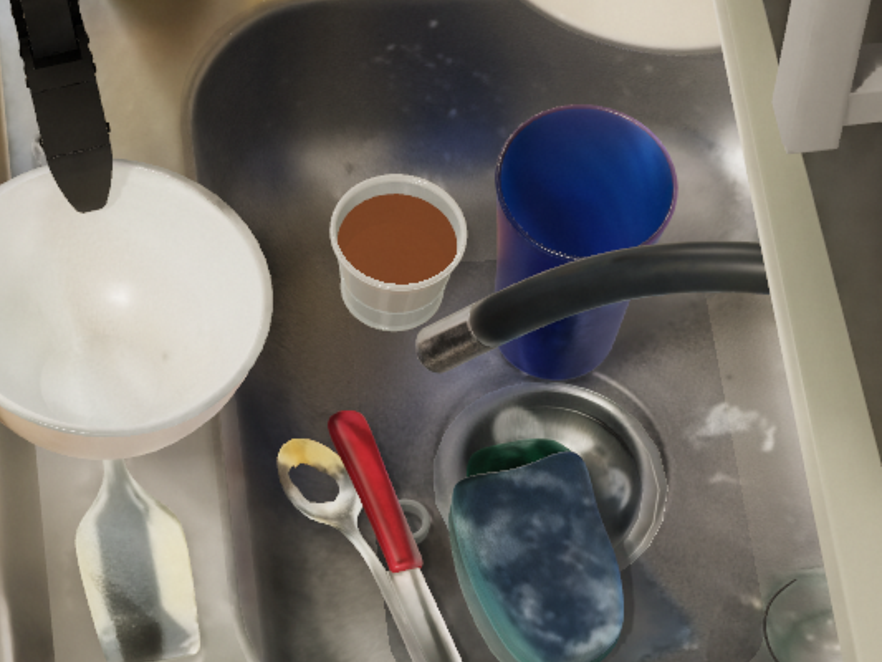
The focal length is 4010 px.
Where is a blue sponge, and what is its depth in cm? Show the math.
Location: (568, 624)
Edges: (463, 596), (612, 547)
Apparent size = sqrt((612 - 463)**2 + (596 - 547)**2) = 157 px
Actual size ~ 7.2 cm
Distance = focal length * actual size / apparent size = 4010 * 7.2 / 157 = 183.9 cm
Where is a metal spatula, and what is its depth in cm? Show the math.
Location: (148, 618)
Edges: (79, 570), (188, 552)
Apparent size = sqrt((188 - 79)**2 + (570 - 552)**2) = 110 px
Actual size ~ 4.7 cm
Distance = focal length * actual size / apparent size = 4010 * 4.7 / 110 = 171.3 cm
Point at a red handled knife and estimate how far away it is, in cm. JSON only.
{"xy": [399, 556], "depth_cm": 184.1}
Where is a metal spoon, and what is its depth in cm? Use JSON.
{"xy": [343, 512], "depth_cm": 186.8}
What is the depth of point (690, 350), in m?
1.928
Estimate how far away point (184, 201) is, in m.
1.642
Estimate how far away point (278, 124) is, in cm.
193.6
